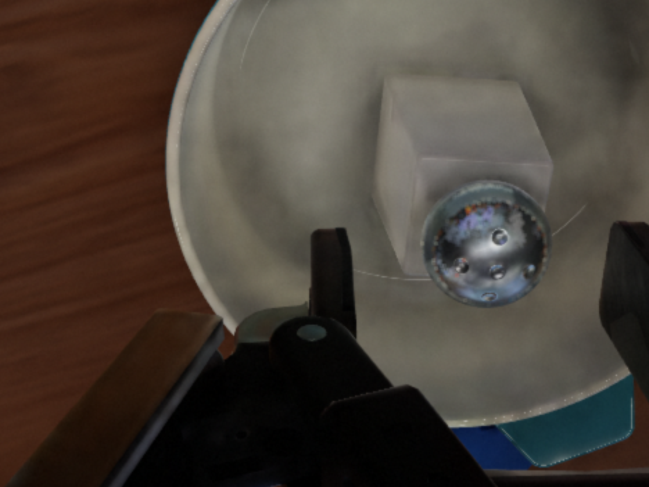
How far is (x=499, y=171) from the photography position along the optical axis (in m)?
0.182

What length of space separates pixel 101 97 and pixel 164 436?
0.150 metres

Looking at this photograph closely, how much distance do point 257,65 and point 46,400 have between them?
0.130 metres

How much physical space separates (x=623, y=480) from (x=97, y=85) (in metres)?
0.180

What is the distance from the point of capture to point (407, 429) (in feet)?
0.322

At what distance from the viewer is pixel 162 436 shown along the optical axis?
0.349 ft

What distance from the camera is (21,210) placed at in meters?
0.250

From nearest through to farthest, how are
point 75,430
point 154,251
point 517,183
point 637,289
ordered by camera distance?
point 75,430
point 637,289
point 517,183
point 154,251

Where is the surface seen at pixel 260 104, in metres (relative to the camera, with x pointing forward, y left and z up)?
(0.234, 0.017, 0.037)

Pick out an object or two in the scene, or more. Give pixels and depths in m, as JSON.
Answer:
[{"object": "salt cellar", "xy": [447, 142], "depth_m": 0.187}]

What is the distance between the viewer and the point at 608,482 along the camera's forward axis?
0.323 ft

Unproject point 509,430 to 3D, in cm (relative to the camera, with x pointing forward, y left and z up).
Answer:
(21.3, -4.5, -4.5)

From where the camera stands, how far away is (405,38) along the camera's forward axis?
227 mm

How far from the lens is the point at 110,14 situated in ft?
0.744

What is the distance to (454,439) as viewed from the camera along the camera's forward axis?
0.096 meters

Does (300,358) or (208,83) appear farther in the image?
(208,83)

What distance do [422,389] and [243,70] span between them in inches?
3.72

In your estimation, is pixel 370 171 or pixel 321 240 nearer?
pixel 321 240
